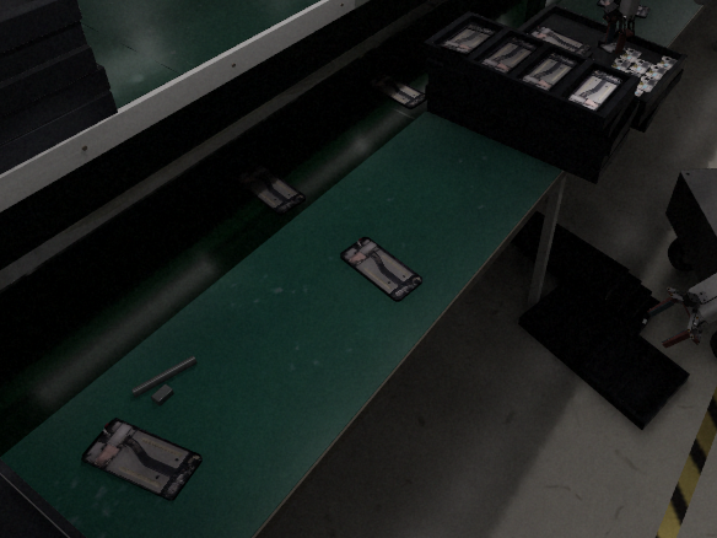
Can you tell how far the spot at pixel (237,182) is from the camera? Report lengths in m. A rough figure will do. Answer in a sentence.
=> In camera coordinates, the spot at pixel (237,182) has a depth of 1.6 m.
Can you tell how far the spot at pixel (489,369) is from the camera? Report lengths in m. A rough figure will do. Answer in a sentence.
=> In camera coordinates, the spot at pixel (489,369) has a depth of 2.1 m.
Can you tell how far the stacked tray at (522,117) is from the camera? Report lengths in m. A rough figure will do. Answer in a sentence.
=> In camera coordinates, the stacked tray at (522,117) has a depth of 1.6 m.
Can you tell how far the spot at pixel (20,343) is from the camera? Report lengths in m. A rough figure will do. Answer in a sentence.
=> In camera coordinates, the spot at pixel (20,343) has a depth of 1.4 m.
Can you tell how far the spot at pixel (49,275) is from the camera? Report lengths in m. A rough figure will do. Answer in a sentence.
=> In camera coordinates, the spot at pixel (49,275) has a depth of 1.5 m.
